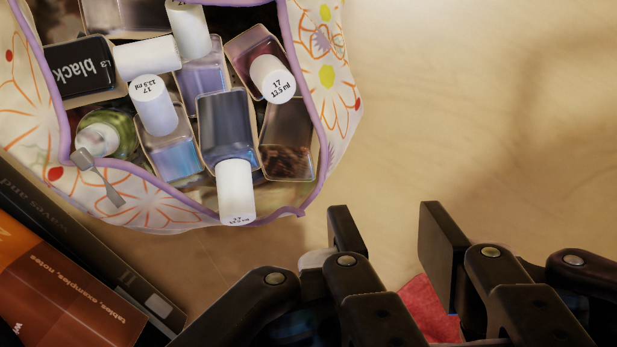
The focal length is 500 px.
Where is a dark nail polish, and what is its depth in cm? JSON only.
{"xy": [236, 138], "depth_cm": 23.5}
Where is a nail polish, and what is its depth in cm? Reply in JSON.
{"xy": [159, 135], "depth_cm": 25.0}
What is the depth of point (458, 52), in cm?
31.6
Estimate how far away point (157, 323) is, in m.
0.312
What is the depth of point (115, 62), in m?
0.231
